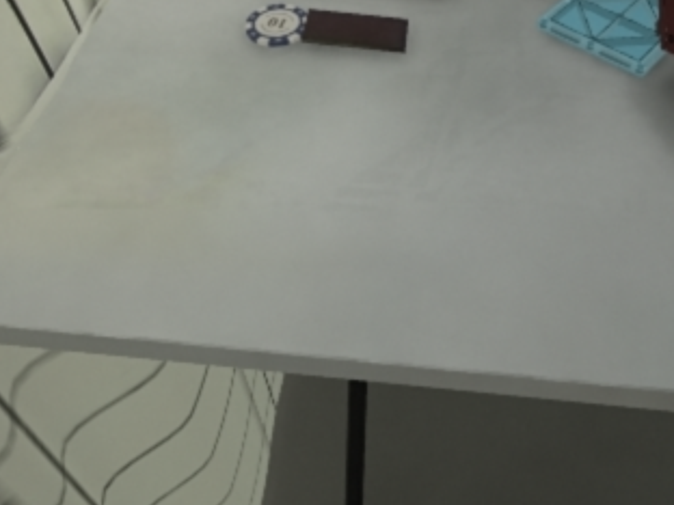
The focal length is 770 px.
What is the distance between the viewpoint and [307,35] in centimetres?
45.9

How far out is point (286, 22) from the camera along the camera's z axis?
473mm

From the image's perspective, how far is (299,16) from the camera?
0.476 metres

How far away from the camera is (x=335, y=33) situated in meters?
0.460

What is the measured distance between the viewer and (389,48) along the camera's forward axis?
45.2 cm

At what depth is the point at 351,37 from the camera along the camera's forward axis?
1.501 feet

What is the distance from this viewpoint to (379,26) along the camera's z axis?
46.3 cm
